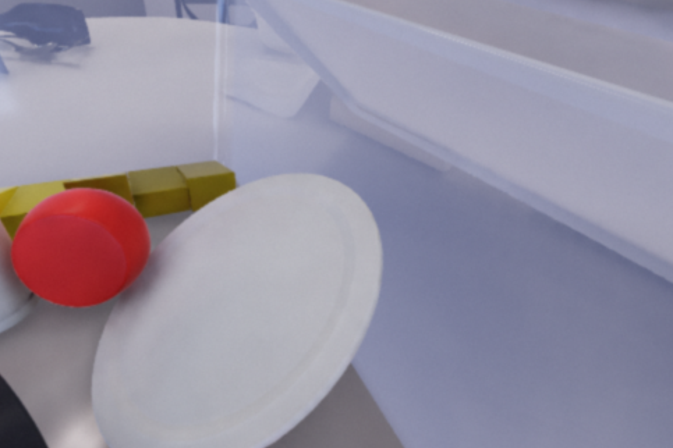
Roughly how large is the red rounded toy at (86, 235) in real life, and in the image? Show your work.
Actual span ≈ 4.7 cm
Edge pixels: (53, 303), (109, 192)
Span in pixels = √((109 − 53)² + (303 − 192)²) = 124 px
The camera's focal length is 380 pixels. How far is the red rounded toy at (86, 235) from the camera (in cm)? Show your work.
Distance from the camera = focal length × actual span / span in pixels = 380 × 4.7 / 124 = 14.4 cm
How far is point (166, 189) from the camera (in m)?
0.208
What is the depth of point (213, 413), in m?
0.103
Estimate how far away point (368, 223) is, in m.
0.121
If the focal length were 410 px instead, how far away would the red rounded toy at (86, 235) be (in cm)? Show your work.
Distance from the camera = focal length × actual span / span in pixels = 410 × 4.7 / 124 = 15.5 cm
